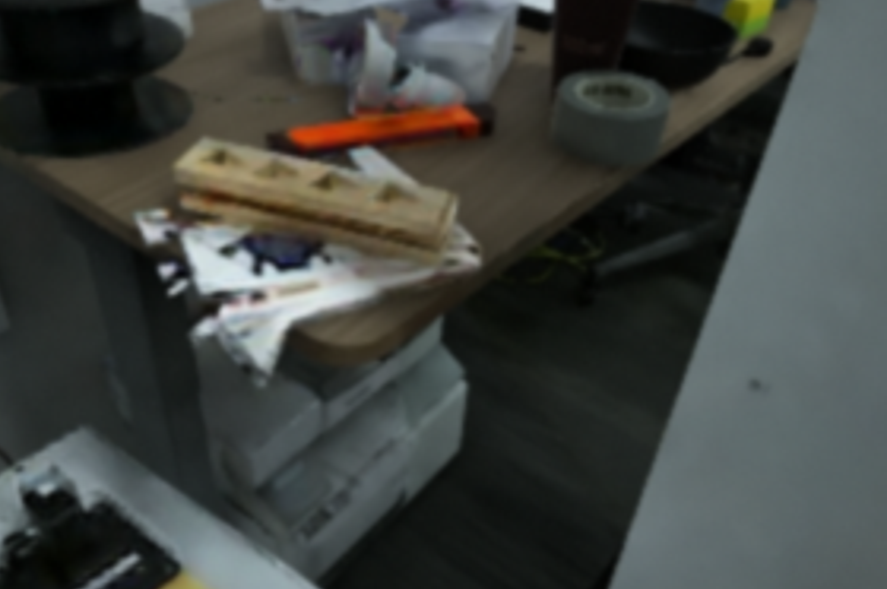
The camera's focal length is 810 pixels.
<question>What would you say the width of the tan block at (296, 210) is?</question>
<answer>It's about 6.1 cm across.</answer>
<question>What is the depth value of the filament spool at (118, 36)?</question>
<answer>Estimated at 72.0 cm.</answer>
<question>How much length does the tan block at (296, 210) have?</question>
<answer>Maybe 23.0 cm.</answer>
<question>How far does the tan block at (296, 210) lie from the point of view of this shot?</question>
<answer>Estimated at 62.4 cm.</answer>
